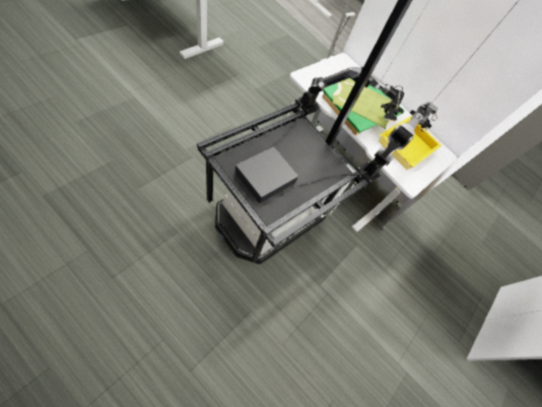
Depth-wise, the surface at (474, 223) or the surface at (396, 166): which comes first?
Answer: surface at (396, 166)
Estimate the camera's range to the board at (355, 125). [meters]
Answer: 1.87
Let me check the distance from the board at (355, 125) to the surface at (517, 87). [meters]
Answer: 0.90
The surface at (392, 347) is less than 4.1 m from camera, true? Yes or no?
Answer: Yes.
How far is the surface at (480, 344) located from the surface at (392, 347) in meters?
Answer: 0.72
How far into the scene is the surface at (300, 406), counting from the camera in meters?
Answer: 1.75
